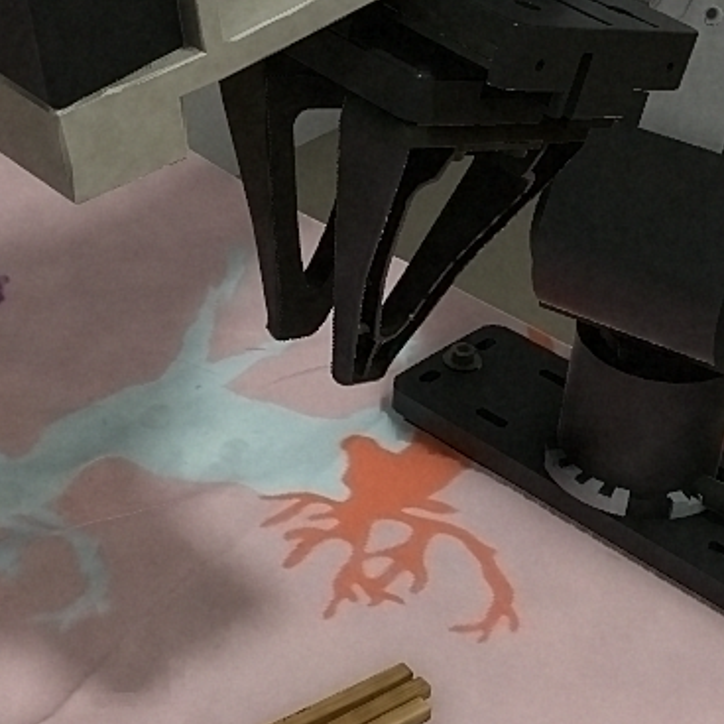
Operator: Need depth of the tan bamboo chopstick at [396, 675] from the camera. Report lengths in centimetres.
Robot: 55.9 cm
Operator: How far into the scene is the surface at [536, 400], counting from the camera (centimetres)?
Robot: 67.9 cm
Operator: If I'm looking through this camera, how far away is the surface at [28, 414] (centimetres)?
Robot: 68.2 cm
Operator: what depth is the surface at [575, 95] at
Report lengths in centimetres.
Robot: 34.6 cm
